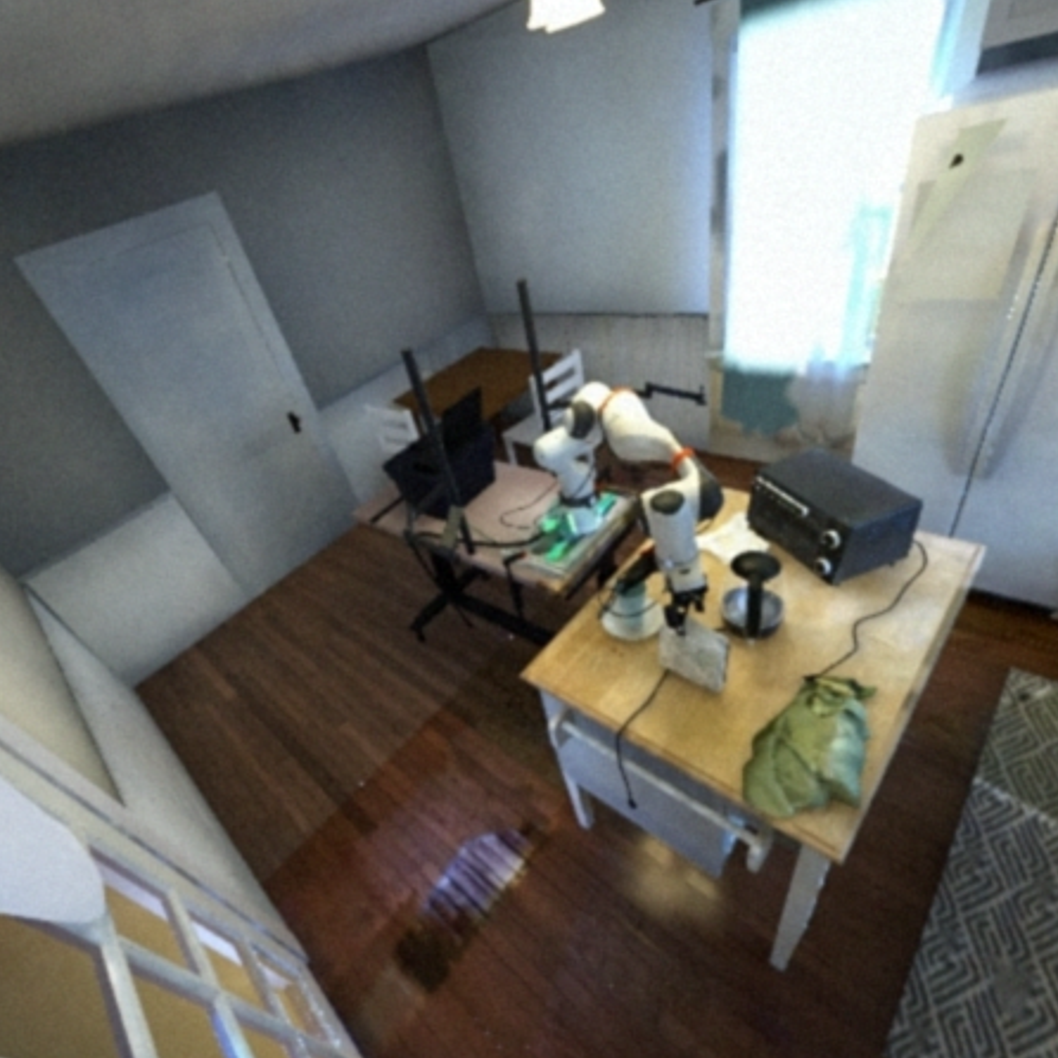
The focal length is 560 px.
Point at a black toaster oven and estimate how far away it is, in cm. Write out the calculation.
Location: (817, 492)
Edges: (804, 564), (856, 466)
Size in pixels = sqrt((856 - 804)^2 + (564 - 466)^2) = 111 px
Real size ≈ 30.4 cm
Depth = focal length * real size / size in pixels = 560 * 30.4 / 111 = 153.4 cm
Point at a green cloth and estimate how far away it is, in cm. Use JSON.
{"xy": [802, 767], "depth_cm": 113.9}
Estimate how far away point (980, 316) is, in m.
1.821
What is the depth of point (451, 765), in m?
2.430
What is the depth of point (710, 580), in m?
1.647
